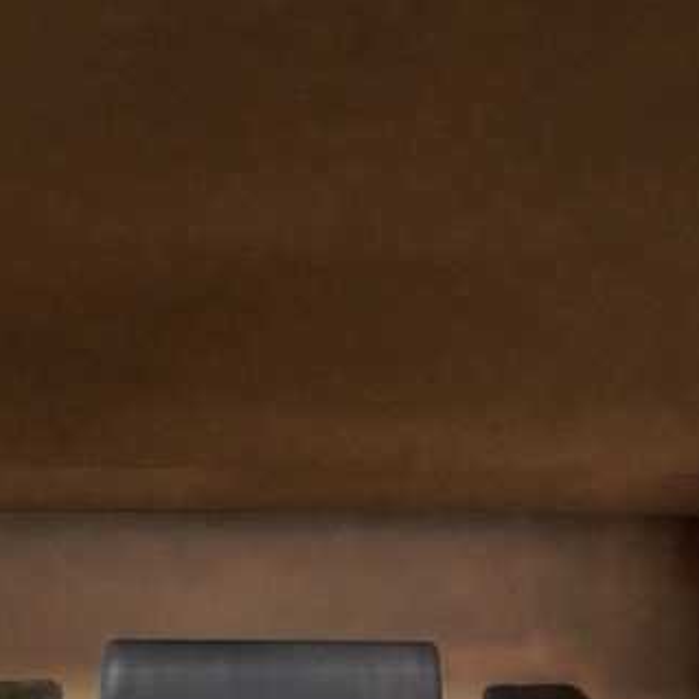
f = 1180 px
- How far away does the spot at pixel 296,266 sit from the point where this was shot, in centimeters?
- 16.5 cm
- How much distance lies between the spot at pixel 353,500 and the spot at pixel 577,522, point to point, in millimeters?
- 65 mm
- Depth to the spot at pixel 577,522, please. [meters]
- 0.333 m
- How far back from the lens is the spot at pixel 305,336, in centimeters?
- 18.7 cm
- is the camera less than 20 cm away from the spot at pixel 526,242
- Yes
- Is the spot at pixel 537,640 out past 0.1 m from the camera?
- Yes
